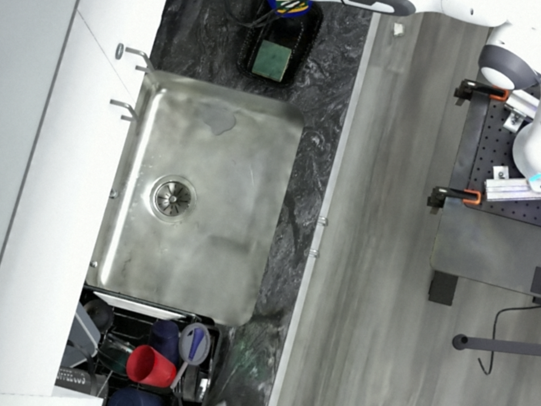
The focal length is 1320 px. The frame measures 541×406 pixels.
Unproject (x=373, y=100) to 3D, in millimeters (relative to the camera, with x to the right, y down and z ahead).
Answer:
(305, -305, 3930)

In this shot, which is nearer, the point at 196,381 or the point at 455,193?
the point at 196,381

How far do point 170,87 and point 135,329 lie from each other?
612mm

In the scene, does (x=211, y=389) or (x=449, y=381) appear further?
(x=449, y=381)

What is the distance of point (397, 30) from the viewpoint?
155.47 inches

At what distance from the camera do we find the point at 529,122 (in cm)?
304.3

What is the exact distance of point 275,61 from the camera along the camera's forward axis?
3.04m

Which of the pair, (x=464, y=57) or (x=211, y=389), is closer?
(x=211, y=389)

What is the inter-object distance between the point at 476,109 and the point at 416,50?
2.994 ft

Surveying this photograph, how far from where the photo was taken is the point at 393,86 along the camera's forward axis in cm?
393.4

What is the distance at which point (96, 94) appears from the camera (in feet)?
5.95

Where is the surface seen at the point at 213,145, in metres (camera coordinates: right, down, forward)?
(-0.137, -0.138, 3.187)

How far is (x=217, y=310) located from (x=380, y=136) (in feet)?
3.33

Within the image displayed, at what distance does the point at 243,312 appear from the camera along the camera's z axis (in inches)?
122.81

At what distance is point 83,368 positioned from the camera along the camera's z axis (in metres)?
2.96

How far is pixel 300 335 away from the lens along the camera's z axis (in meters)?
3.83

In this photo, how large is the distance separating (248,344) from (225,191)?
40.5cm
